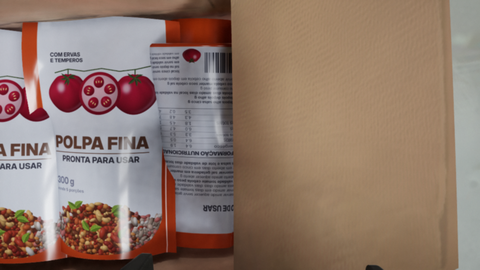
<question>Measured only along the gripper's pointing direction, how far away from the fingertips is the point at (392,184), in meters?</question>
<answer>~0.096 m</answer>
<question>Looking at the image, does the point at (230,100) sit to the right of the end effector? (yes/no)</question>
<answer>no</answer>
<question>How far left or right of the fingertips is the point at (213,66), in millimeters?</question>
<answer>left 31 mm</answer>
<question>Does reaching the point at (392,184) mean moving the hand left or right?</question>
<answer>right</answer>
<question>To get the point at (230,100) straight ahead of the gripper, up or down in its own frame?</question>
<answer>down</answer>
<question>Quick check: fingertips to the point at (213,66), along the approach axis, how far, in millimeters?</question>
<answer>~191 mm</answer>
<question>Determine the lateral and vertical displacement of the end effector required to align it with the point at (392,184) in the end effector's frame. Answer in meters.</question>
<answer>right 0.068 m, down 0.029 m</answer>
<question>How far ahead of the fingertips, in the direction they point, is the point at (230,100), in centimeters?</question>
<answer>~18.7 cm</answer>
